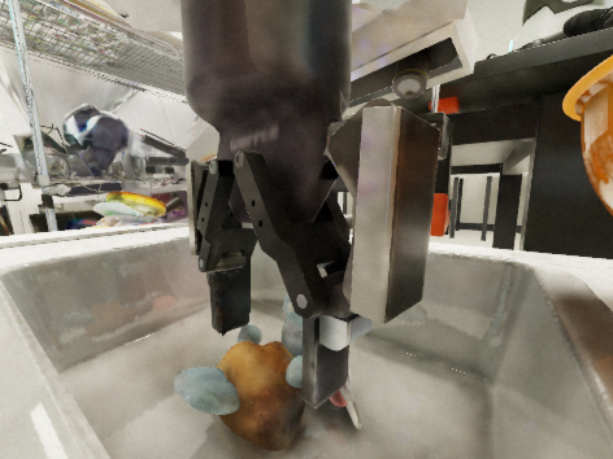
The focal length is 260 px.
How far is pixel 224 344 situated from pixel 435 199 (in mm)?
303

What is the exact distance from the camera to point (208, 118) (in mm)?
119

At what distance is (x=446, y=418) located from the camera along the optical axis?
0.12 metres

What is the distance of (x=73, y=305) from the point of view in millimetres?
154

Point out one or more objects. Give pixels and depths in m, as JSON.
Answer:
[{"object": "plush toy", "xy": [268, 400], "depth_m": 0.108}]

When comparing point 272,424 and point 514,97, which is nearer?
point 272,424

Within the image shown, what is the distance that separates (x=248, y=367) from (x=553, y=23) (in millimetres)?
639

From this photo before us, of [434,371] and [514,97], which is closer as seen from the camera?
[434,371]

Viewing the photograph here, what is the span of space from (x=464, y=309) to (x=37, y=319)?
0.788 ft

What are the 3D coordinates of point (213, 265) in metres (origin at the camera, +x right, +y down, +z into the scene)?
(-0.053, 0.020, 0.143)

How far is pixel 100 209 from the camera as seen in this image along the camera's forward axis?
89.6cm

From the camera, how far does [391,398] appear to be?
13.1cm

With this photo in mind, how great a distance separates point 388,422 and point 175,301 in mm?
170

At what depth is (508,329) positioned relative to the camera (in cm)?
13.2

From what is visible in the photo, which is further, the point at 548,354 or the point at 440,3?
the point at 440,3

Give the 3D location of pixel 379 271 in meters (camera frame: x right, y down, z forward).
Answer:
(0.019, 0.011, 0.069)

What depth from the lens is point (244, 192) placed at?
97mm

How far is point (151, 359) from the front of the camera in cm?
16.0
